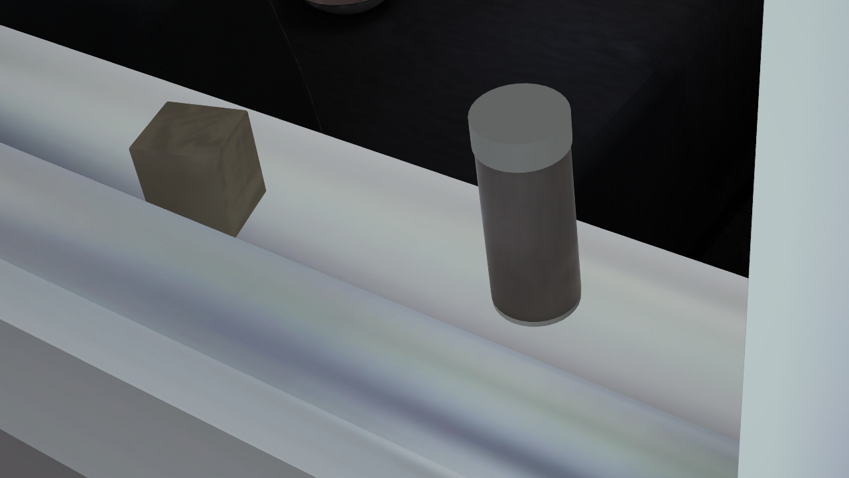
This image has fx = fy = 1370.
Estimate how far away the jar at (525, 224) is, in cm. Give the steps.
Real size ≈ 12.3 cm
Endpoints: (517, 83), (532, 326)
Size in pixels = √((532 - 517)² + (326 - 83)²) = 243 px
Depth = focal length · real size / size in pixels = 1370 · 12.3 / 243 = 69.3 cm
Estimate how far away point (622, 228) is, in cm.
168.2
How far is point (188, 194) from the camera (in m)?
0.746
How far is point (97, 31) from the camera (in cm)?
132.6
